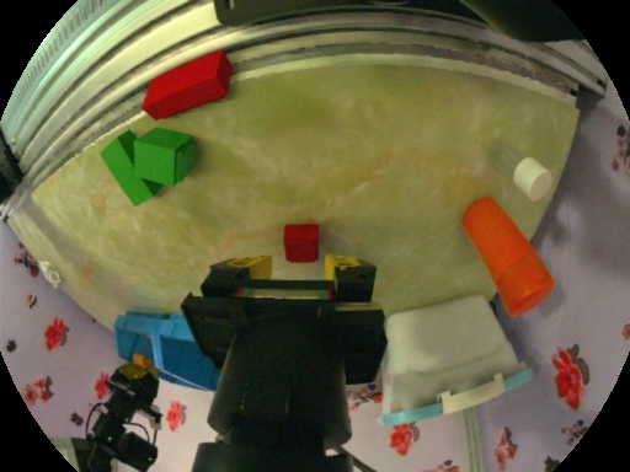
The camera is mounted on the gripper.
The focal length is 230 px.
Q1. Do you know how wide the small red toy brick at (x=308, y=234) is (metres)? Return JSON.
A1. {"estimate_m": 0.031}

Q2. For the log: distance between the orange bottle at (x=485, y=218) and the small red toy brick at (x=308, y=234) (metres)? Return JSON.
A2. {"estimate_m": 0.172}

